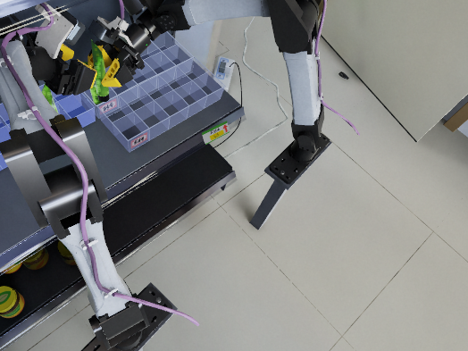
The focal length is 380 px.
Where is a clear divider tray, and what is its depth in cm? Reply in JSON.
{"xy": [129, 116], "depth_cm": 93.9}
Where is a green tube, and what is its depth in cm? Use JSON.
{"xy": [104, 93], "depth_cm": 85.1}
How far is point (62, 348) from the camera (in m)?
1.112
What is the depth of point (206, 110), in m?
1.040
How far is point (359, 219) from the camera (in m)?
1.470
